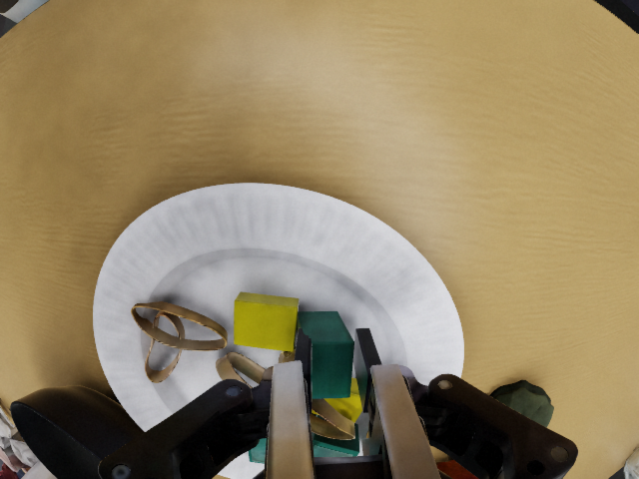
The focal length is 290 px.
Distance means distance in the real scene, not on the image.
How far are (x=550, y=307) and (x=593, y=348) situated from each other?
104 millimetres

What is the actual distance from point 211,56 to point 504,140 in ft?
0.55

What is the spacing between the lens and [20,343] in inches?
6.59

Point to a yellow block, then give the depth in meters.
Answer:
[272, 332], 0.139 meters

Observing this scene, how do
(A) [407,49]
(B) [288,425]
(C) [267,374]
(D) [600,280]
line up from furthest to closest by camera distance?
(D) [600,280]
(A) [407,49]
(C) [267,374]
(B) [288,425]

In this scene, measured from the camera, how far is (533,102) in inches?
4.97

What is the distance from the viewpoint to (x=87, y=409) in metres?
0.13

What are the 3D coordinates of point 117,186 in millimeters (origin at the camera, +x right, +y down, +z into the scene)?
(-118, -31, 138)

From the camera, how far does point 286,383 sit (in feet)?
0.26

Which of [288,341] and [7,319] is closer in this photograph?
[288,341]

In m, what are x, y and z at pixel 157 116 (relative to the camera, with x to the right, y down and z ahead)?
(-0.089, -0.067, 0.130)

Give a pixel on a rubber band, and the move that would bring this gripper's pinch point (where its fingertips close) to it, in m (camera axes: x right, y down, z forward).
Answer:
[168,338], offset (-0.090, 0.002, 0.000)

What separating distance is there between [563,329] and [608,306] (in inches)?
2.62

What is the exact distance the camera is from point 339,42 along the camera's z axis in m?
0.12

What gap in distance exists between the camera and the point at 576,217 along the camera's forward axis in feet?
0.46

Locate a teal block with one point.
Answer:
(325,342)

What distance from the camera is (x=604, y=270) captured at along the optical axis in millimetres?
149

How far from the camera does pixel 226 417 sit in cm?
7.4

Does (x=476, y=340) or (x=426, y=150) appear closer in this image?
(x=426, y=150)

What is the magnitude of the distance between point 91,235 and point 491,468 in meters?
0.23
